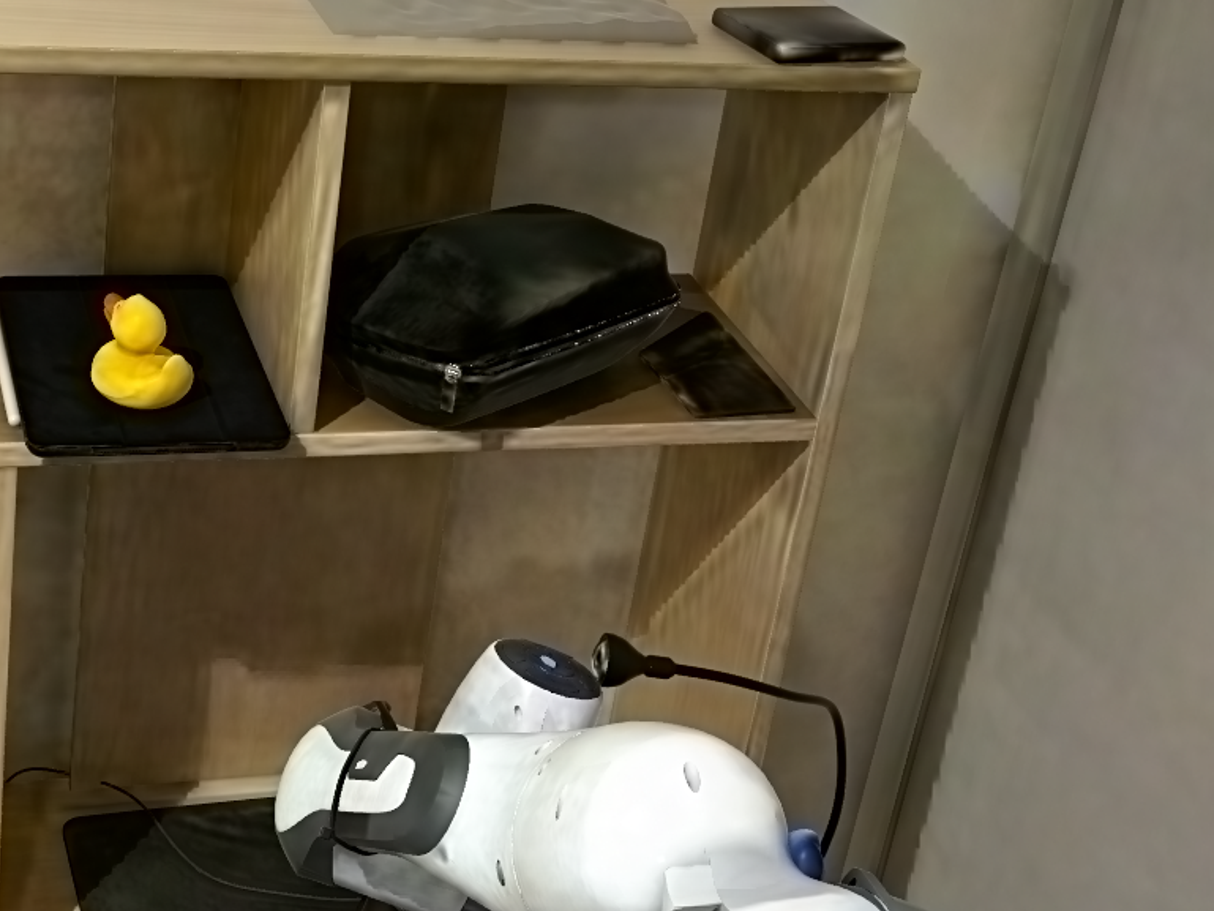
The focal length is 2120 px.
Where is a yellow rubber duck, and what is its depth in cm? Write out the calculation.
Pixel: (155, 368)
Edge pixels: (135, 408), (155, 305)
Size in the image = √((155 − 135)² + (408 − 305)²) = 105 px
Real size ≈ 7.1 cm
Depth = focal length × real size / size in the image = 2120 × 7.1 / 105 = 143.4 cm
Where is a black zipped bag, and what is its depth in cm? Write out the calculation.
Pixel: (548, 288)
Edge pixels: (478, 213), (520, 402)
Size in the image = √((520 − 478)² + (402 − 213)²) = 194 px
Real size ≈ 14.3 cm
Depth = focal length × real size / size in the image = 2120 × 14.3 / 194 = 156.3 cm
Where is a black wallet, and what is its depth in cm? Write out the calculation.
Pixel: (824, 33)
Edge pixels: (730, 35), (890, 35)
Size in the image = 890 − 730 = 160 px
Real size ≈ 11.1 cm
Depth = focal length × real size / size in the image = 2120 × 11.1 / 160 = 147.1 cm
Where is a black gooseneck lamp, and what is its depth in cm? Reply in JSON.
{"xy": [618, 660], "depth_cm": 128.0}
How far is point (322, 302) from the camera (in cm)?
140.4
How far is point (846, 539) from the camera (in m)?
1.988
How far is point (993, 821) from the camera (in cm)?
198.7
